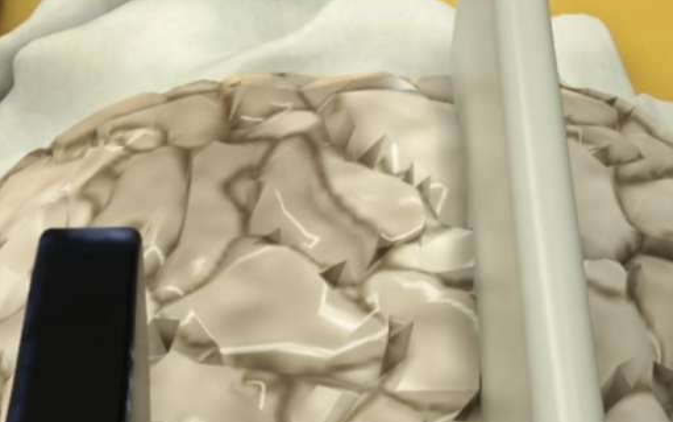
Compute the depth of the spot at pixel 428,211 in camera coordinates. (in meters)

0.174 meters.

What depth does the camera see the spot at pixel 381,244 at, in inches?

6.7 inches.

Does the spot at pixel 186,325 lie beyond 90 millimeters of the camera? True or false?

True.

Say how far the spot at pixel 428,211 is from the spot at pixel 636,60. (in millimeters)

308 millimeters.

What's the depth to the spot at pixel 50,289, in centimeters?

10.0 centimeters.

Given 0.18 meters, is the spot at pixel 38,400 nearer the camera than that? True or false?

True.

